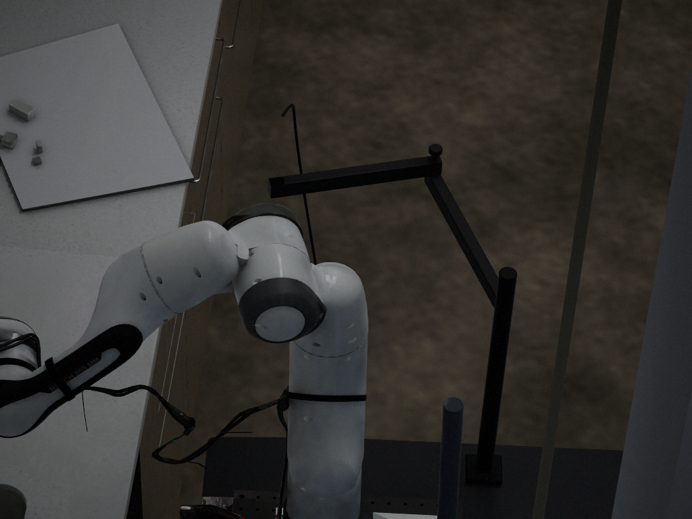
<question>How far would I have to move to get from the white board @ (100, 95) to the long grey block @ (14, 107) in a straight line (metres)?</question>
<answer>Looks like 0.16m.</answer>
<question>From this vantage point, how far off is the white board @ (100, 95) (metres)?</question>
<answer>Roughly 4.88m from the viewpoint.</answer>
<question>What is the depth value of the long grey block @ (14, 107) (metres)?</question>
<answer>Close to 4.82m.</answer>
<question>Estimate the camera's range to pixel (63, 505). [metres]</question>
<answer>Estimated at 4.22m.</answer>
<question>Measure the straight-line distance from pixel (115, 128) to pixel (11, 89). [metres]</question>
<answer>Somewhere around 0.21m.</answer>
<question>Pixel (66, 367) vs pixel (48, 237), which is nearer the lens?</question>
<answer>Pixel (66, 367).</answer>
